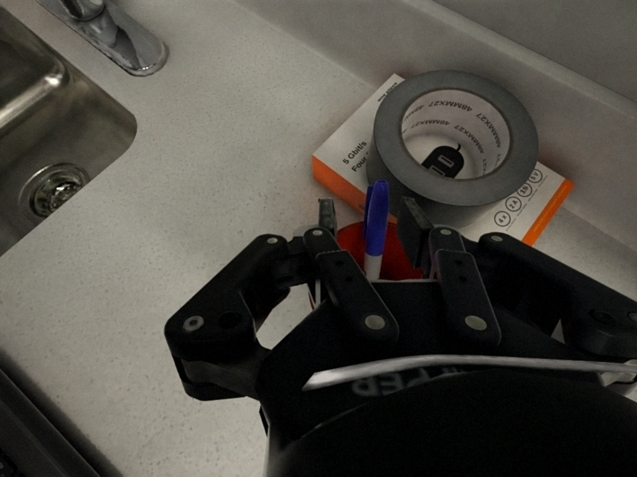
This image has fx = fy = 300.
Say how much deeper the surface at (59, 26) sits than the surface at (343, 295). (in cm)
The camera's distance to the surface at (59, 26) is greater than its distance to the surface at (343, 295) by 31.0 centimeters.
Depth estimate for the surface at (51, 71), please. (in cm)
The distance between the lens and the surface at (51, 71) is 54.0 centimeters.
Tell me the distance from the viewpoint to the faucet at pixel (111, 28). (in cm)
From the lens, the faucet at pixel (111, 28) is about 36.2 centimeters away.
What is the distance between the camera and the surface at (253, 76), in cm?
The surface at (253, 76) appears at a camera distance of 35.6 centimeters.
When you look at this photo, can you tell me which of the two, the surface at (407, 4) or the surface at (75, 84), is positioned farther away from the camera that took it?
Ranking the surface at (407, 4) and the surface at (75, 84) by depth, the farther comes out as the surface at (75, 84).
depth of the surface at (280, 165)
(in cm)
The surface at (280, 165) has a depth from the camera of 31.6 centimeters.
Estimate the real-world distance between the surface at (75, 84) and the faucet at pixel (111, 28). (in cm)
The surface at (75, 84) and the faucet at pixel (111, 28) are 27.2 centimeters apart.
